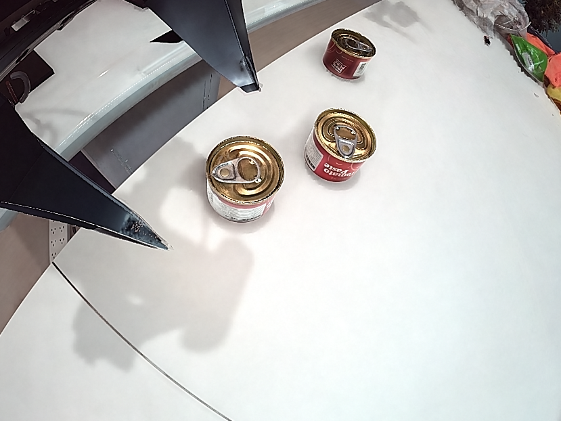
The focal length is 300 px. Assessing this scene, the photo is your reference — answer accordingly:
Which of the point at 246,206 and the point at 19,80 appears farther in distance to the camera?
the point at 19,80

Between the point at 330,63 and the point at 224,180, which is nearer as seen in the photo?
the point at 224,180

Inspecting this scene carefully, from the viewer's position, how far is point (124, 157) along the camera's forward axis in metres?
0.544

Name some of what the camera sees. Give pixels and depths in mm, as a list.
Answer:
- red can (249,187): 201 mm
- plastic bag (484,14): 543 mm
- pot plant (539,12): 548 mm
- green packet (530,53): 515 mm

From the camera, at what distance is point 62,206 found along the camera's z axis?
0.063 m

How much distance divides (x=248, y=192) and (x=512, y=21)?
2.930 ft

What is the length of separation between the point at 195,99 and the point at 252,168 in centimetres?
50.5

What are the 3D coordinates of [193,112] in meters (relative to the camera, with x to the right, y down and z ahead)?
(-0.205, -0.232, 0.659)

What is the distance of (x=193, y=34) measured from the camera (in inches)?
4.96

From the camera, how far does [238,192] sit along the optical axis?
0.650ft

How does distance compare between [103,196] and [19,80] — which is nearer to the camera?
[103,196]

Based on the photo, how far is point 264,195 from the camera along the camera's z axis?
20.0cm

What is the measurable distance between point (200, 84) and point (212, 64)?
1.725ft

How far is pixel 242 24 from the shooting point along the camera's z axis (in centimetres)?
12.1

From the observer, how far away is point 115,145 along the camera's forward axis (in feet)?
1.616

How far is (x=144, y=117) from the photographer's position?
1.694 ft

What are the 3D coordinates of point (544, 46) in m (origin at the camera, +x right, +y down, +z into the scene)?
(0.744, -0.486, 0.527)

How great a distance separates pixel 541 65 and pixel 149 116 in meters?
0.956
